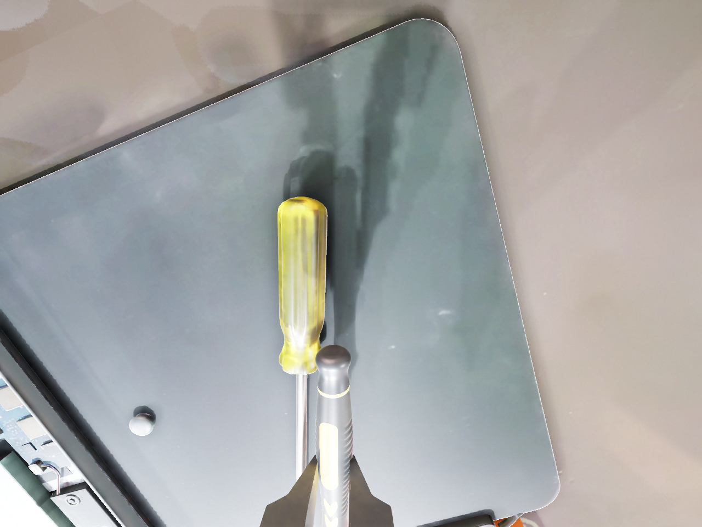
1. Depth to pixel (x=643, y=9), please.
125 millimetres
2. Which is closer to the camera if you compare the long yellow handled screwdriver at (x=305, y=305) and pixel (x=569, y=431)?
the long yellow handled screwdriver at (x=305, y=305)
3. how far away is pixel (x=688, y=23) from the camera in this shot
126 millimetres
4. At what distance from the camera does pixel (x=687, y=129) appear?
138 millimetres
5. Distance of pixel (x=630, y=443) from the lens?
189 millimetres
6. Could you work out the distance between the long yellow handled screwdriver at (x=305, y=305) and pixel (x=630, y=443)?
232 millimetres
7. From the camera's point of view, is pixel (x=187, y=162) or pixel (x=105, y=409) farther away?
pixel (x=105, y=409)
